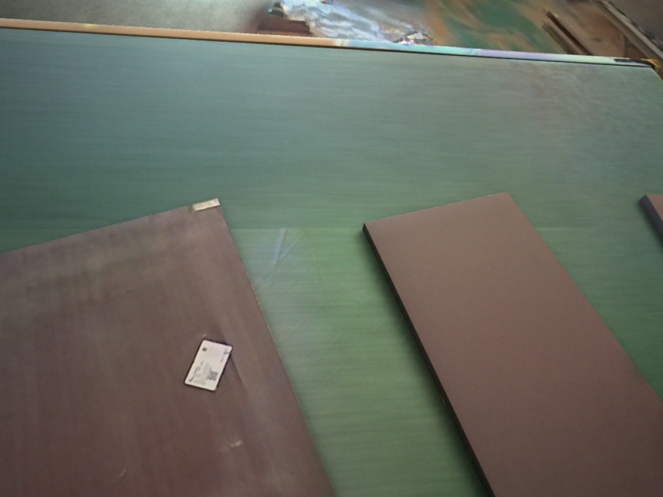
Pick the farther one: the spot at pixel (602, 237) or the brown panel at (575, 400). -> spot at pixel (602, 237)
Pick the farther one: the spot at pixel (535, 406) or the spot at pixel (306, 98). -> spot at pixel (306, 98)
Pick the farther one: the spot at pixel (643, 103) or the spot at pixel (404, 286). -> spot at pixel (643, 103)
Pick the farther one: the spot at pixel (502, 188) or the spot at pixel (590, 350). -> spot at pixel (502, 188)
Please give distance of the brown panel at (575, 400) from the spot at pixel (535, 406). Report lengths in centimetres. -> 6.3
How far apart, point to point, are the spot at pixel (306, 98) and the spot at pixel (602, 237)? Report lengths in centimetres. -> 66.6
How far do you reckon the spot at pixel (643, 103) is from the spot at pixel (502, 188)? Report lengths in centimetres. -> 57.8
